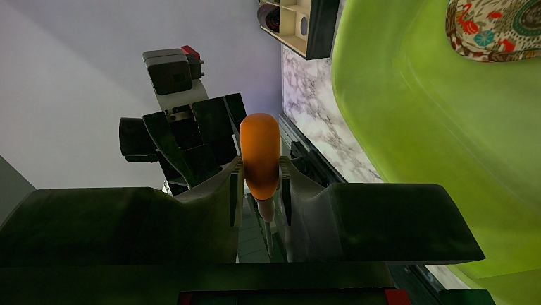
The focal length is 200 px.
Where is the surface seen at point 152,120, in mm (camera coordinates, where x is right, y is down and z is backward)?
(-123, -33, -203)

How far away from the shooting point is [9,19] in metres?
0.466

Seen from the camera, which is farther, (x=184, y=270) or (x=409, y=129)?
(x=409, y=129)

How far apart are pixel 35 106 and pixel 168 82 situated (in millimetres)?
682

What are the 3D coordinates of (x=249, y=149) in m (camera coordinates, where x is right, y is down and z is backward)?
(-0.013, -0.002, -0.124)

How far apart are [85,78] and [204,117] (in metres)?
0.588

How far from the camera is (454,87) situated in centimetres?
19.0

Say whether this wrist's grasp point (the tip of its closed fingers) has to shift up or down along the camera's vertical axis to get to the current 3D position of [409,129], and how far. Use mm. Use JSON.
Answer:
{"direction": "up", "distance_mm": 26}

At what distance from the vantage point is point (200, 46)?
0.592 m

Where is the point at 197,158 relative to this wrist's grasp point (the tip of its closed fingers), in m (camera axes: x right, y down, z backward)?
(-0.084, 0.007, -0.100)

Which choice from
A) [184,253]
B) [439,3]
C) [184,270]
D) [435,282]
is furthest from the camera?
[435,282]

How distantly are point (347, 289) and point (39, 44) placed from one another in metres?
0.826

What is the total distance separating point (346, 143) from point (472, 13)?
24.3cm

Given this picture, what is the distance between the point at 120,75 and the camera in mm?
584

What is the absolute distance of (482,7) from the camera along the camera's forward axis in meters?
0.152

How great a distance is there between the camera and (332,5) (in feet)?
1.040

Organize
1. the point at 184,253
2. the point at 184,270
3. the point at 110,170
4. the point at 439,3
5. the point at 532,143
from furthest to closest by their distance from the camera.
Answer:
the point at 110,170 > the point at 439,3 > the point at 532,143 > the point at 184,253 > the point at 184,270

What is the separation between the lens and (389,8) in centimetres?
20.3

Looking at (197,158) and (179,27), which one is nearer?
(197,158)

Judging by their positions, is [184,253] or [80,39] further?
[80,39]

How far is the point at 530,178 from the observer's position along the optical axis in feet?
0.506

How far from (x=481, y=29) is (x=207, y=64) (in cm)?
62.5

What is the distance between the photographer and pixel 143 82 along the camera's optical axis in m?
0.609

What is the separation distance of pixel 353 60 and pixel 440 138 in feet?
0.416

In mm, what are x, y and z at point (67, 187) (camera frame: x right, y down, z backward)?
(-770, 133, -742)

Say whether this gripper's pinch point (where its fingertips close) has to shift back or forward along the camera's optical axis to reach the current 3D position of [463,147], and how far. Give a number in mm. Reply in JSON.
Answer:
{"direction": "forward", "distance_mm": 47}

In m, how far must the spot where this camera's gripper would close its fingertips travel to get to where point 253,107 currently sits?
0.629
